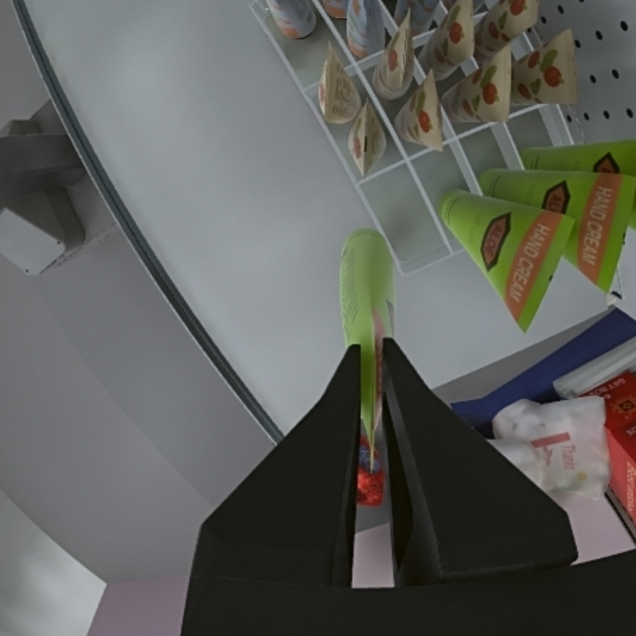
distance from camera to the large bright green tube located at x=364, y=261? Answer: 6.4 inches
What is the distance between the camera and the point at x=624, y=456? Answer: 38.9 inches
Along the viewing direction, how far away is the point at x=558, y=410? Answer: 48.6 inches
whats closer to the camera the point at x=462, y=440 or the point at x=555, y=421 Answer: the point at x=462, y=440
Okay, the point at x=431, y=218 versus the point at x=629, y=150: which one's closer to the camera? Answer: the point at x=629, y=150
